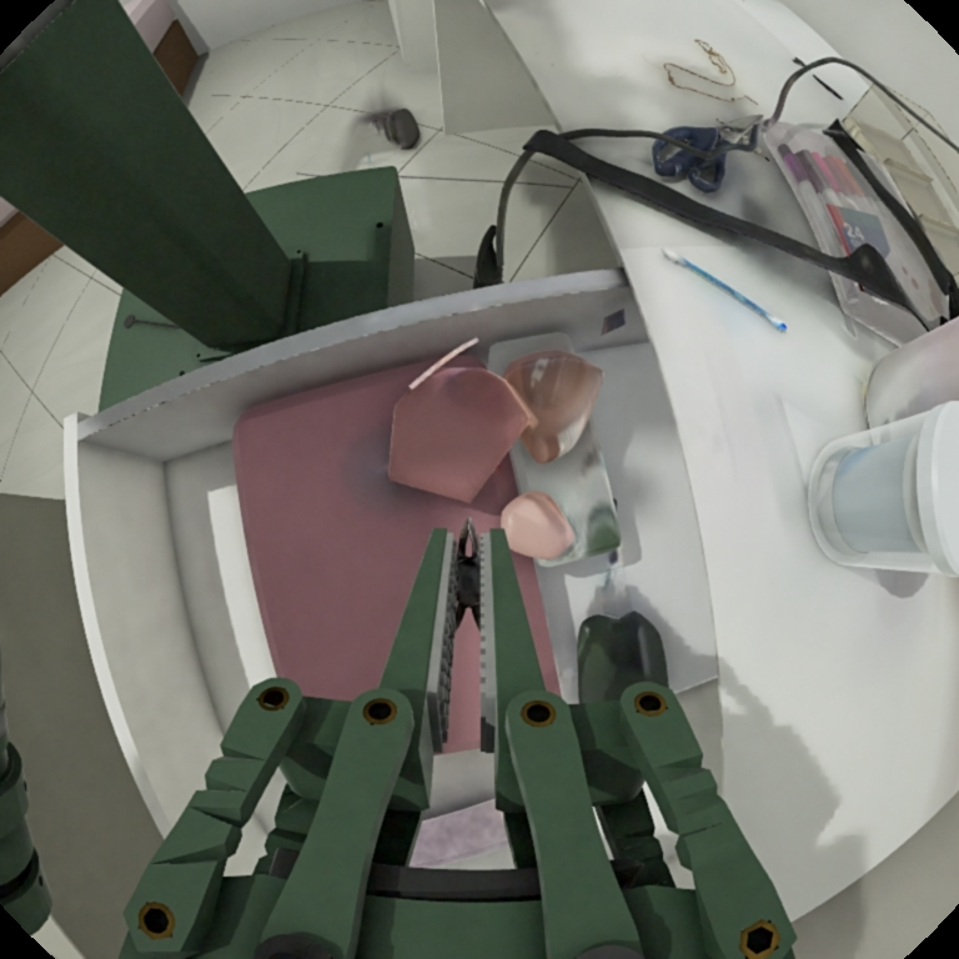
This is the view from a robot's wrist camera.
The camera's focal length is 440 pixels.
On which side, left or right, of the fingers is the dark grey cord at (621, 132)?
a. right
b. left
a. right
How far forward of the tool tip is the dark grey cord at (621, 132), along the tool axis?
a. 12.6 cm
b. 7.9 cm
a. 12.6 cm
